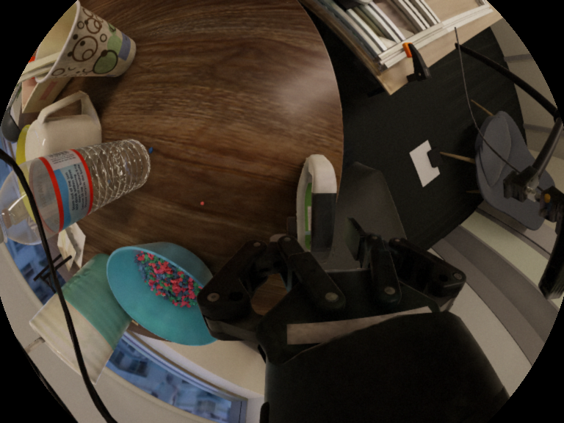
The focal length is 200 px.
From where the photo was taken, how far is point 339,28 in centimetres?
33.6

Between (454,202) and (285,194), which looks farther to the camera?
(454,202)

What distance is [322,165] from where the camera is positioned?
15.6 cm

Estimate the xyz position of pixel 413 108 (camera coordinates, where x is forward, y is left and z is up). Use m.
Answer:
(1.053, -0.890, 0.701)

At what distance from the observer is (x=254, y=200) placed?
0.730 feet

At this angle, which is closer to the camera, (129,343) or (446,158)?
(129,343)

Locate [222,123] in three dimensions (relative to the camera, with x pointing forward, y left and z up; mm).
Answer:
(191, 61, 92)

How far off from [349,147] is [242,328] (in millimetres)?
1265

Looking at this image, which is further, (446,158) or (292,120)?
(446,158)

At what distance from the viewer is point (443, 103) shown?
1.01 metres

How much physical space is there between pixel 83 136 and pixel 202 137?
0.556 feet

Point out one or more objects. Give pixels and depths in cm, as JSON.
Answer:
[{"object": "white rectangular sheet", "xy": [419, 161], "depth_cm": 118.7}, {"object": "patterned cup", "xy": [114, 54], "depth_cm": 11.8}, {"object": "blue bowl", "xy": [122, 269], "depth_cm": 21.2}]

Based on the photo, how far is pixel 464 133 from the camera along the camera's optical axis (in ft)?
3.55

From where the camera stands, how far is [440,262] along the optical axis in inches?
3.52

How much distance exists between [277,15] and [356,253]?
0.25 meters

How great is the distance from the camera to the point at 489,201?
89.0 centimetres

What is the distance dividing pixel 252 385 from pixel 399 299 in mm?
1336

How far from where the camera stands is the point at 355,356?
0.109 ft
